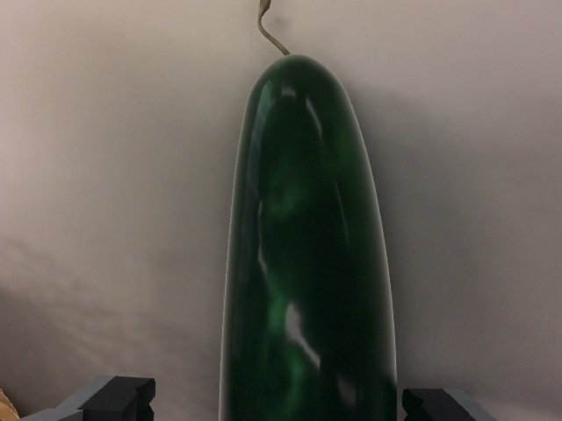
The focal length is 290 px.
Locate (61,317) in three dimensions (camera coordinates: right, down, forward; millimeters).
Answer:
(-94, 46, 125)

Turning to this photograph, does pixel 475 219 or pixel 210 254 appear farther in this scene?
pixel 210 254

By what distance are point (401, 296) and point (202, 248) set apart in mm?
71

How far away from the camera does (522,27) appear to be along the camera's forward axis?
8.8 cm

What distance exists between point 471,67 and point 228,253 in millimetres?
93

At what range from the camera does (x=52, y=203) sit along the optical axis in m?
0.129

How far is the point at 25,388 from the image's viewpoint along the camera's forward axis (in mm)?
128

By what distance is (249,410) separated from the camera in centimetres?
6.2

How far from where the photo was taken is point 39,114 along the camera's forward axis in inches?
5.24

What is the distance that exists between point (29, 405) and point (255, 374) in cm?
13.3

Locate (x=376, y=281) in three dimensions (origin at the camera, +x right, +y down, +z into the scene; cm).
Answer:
(2.1, 1.6, 6.5)

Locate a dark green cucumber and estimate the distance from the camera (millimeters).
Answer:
(279,307), 61 millimeters

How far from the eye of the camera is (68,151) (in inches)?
5.04

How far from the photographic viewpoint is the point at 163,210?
11.5cm

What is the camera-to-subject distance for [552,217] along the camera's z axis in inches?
3.30

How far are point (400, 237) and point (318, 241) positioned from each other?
0.044 metres

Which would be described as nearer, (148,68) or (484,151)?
(484,151)
